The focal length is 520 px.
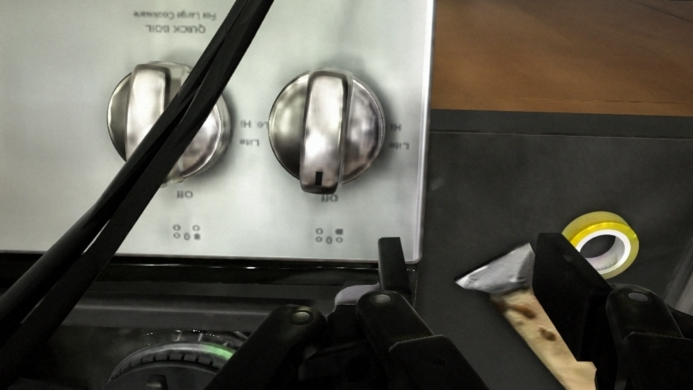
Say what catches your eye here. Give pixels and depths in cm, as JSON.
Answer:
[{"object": "stove knob", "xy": [326, 144], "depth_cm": 20.1}, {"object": "yellow tape roll", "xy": [603, 222], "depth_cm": 31.8}]

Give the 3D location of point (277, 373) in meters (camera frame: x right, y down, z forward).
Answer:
(-0.013, 0.033, 0.096)

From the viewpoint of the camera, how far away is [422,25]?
225 millimetres

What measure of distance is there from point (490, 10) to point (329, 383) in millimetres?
815

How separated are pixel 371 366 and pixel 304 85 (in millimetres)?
133

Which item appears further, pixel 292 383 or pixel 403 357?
pixel 292 383

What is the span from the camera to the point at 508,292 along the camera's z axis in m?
0.350

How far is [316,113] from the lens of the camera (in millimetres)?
199

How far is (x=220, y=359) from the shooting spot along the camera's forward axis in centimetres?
31.8

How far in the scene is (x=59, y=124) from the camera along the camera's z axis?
23.9 centimetres

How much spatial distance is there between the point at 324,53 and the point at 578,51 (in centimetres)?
47.6

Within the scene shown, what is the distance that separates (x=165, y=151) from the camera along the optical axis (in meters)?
0.094

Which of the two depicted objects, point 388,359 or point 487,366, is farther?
point 487,366

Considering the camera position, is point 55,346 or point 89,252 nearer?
point 89,252

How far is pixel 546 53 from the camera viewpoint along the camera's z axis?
585 millimetres

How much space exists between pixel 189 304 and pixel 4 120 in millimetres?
120

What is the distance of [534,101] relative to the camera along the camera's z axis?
0.439 metres

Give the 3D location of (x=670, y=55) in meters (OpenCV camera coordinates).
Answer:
(0.371, -0.160, 0.591)
